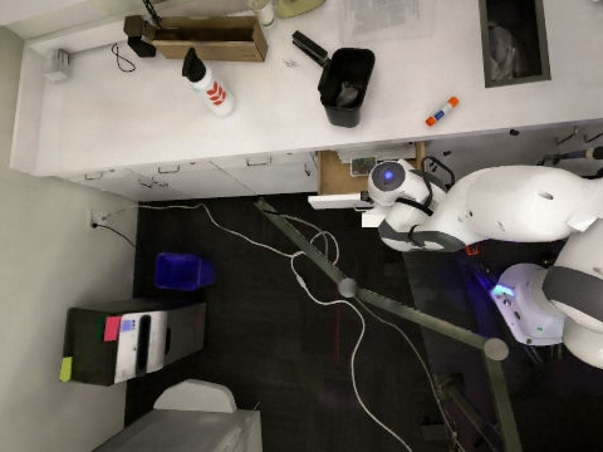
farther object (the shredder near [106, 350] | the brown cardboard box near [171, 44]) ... The shredder.
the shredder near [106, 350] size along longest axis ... 0.7m.
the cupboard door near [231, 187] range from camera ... 1.8m.
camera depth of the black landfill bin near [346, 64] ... 1.0m.
